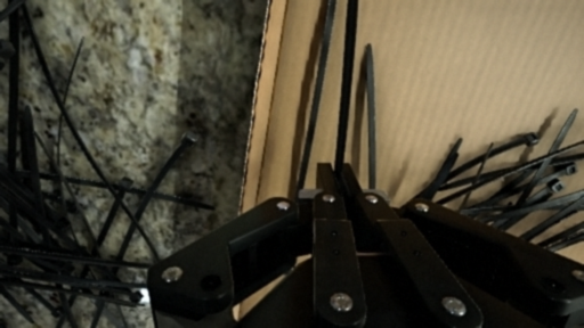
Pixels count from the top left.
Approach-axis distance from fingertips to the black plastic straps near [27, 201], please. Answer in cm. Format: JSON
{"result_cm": 3.1}
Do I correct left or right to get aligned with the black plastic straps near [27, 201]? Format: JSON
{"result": "left"}
